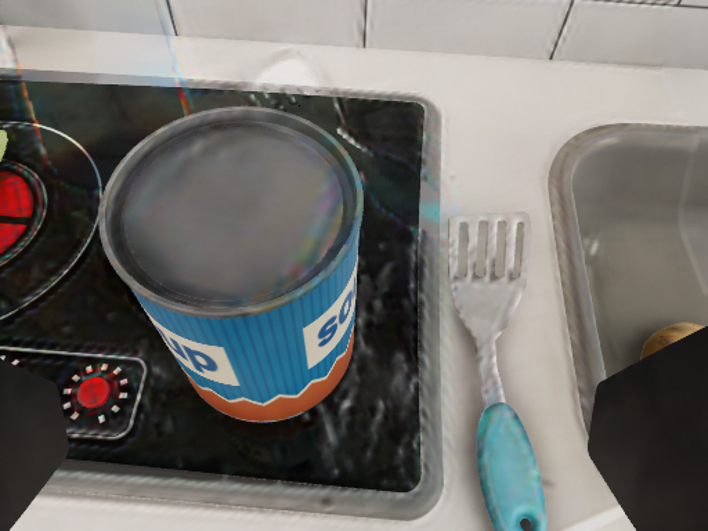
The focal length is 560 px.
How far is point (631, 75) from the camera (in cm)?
29.6
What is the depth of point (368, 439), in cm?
19.2
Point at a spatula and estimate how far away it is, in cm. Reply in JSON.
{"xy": [513, 447], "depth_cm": 18.4}
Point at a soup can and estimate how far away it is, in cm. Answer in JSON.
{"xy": [277, 296], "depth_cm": 12.9}
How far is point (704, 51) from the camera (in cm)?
29.1
